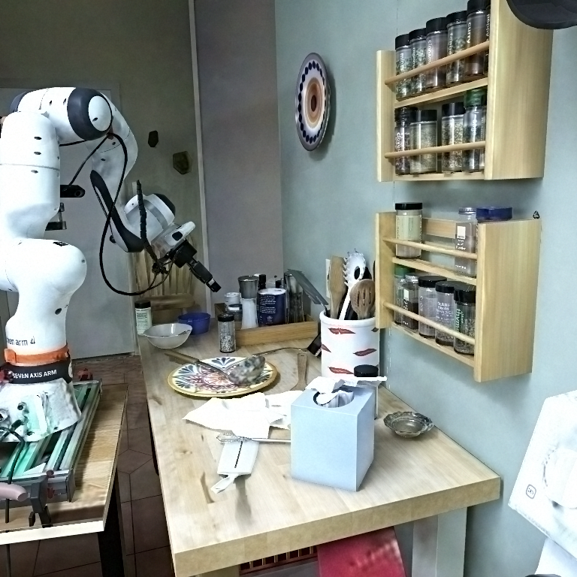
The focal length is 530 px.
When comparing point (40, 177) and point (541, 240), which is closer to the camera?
point (541, 240)

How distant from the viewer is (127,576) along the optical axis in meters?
1.24

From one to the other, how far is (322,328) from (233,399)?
0.853 ft

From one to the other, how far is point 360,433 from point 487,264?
1.067 feet

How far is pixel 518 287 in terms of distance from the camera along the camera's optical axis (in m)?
0.76

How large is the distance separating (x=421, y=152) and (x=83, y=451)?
88.4 centimetres

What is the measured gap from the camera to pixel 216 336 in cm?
168.4

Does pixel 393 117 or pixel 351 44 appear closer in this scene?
pixel 393 117

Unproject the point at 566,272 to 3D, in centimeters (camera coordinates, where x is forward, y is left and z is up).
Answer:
(71.9, -37.8, 2.2)

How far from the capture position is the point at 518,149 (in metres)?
0.72

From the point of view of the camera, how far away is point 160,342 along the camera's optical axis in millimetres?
1524

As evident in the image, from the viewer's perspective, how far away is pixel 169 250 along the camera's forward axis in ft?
4.96

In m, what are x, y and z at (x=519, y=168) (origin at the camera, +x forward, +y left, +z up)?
(0.724, -0.317, 0.164)

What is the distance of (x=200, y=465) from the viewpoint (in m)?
0.93

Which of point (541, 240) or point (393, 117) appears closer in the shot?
point (541, 240)

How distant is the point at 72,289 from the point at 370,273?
26.39 inches

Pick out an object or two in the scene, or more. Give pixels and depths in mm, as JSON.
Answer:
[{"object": "blue tissue box", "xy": [319, 457], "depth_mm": 853}, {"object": "metal turner", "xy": [299, 276], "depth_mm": 1298}, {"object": "wooden spice shelf", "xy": [512, 62], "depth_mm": 690}, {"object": "slotted wooden spoon", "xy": [361, 286], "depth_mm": 1125}]

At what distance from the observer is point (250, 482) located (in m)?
0.87
